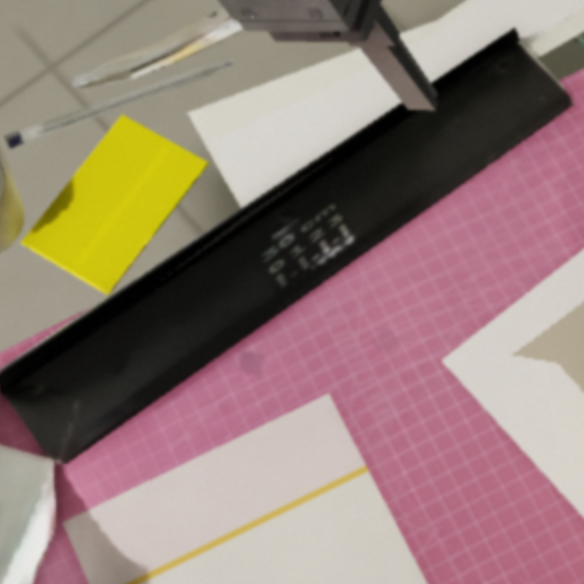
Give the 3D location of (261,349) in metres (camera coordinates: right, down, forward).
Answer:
(-0.016, 0.030, 0.910)

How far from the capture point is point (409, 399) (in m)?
0.888

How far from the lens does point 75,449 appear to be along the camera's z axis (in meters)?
0.897

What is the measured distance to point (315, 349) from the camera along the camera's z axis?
90.6 cm

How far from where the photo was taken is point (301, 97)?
972mm

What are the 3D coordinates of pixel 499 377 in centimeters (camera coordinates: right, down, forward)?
(10.6, 4.4, 88.4)

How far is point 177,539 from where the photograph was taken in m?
0.871

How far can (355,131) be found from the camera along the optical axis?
0.958m

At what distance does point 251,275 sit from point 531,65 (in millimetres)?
197

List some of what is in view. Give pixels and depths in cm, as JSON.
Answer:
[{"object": "white paper sheet", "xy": [291, 577], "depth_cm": 85.6}, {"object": "pink cutting mat", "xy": [583, 169], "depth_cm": 93.1}, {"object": "long black bar", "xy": [315, 231], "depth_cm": 93.2}, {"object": "yellow rectangular sheet", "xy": [113, 195], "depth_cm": 95.9}]

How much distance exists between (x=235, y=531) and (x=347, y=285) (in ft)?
0.475

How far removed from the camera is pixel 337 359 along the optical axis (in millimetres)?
902

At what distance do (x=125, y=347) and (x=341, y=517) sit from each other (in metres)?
0.149

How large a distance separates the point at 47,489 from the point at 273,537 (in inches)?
4.62

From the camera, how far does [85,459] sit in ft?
2.941
